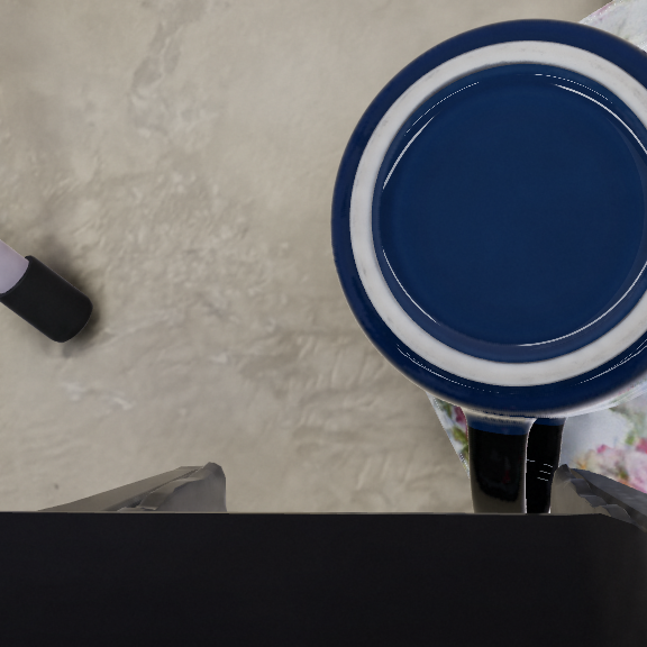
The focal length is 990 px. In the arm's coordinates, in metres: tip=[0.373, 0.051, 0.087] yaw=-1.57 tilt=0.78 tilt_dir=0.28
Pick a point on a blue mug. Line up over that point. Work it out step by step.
Blue mug: at (484, 197)
Going straight down, the gripper lands at: (487, 423)
Error right in the image: about 0.001 m
Error up in the image: about 0.047 m
Image right, in the arm's axes = (cos(yaw), sin(yaw)) = (cos(-1.57), sin(-1.57)) = (0.001, -1.000)
Image up, in the arm's axes = (-sin(yaw), cos(yaw)) = (1.000, 0.001)
Move = error right * image right + error up * image up = 0.001 * (0.001, -1.000) + 0.047 * (1.000, 0.001) = (0.047, -0.001) m
New position = tip + move = (0.373, 0.051) + (0.047, -0.001) = (0.420, 0.050) m
Distance to move = sqrt(0.047^2 + (-0.001)^2) = 0.047 m
Lined up to begin with (within 0.02 m)? 0.047 >= 0.02, so no
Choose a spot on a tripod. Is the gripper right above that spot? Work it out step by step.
Tripod: at (12, 284)
Going straight down, the gripper lands at: (487, 423)
Error right in the image: about -0.160 m
Error up in the image: about 0.037 m
Image right, in the arm's axes = (cos(yaw), sin(yaw)) = (cos(-1.57), sin(-1.57)) = (0.001, -1.000)
Image up, in the arm's axes = (-sin(yaw), cos(yaw)) = (1.000, 0.001)
Move = error right * image right + error up * image up = -0.160 * (0.001, -1.000) + 0.037 * (1.000, 0.001) = (0.037, 0.160) m
New position = tip + move = (0.373, 0.051) + (0.037, 0.160) = (0.410, 0.211) m
Distance to move = sqrt(0.037^2 + 0.160^2) = 0.164 m
Lined up (within 0.02 m)? 0.164 >= 0.02, so no
